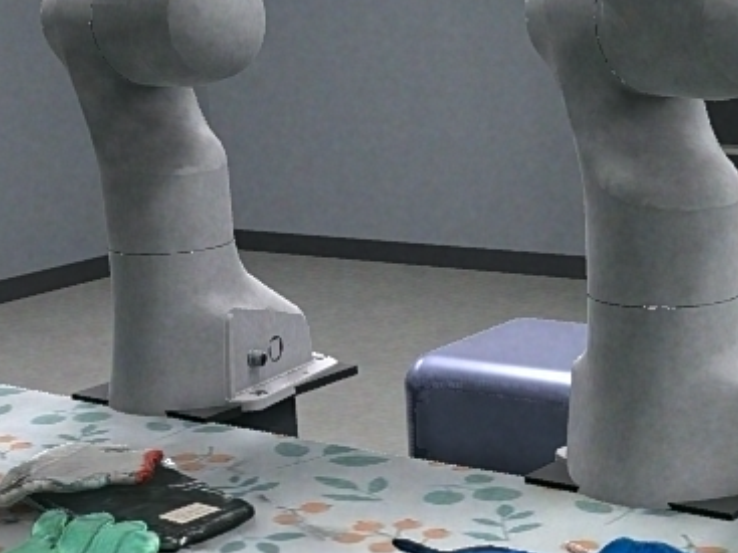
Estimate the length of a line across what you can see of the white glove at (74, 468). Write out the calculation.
Physical size ~ 12.1 cm
Edge pixels: (0, 481), (162, 453)
Apparent size = sqrt((162 - 0)**2 + (481 - 453)**2) = 164 px
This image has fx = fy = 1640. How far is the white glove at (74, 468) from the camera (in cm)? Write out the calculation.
Depth = focal length * physical size / apparent size = 1640 * 12.1 / 164 = 121.0 cm
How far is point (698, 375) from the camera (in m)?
1.131
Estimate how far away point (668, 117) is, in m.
1.144
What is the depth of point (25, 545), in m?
1.107
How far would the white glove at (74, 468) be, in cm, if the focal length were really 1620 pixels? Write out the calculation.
Depth = focal length * physical size / apparent size = 1620 * 12.1 / 164 = 119.5 cm
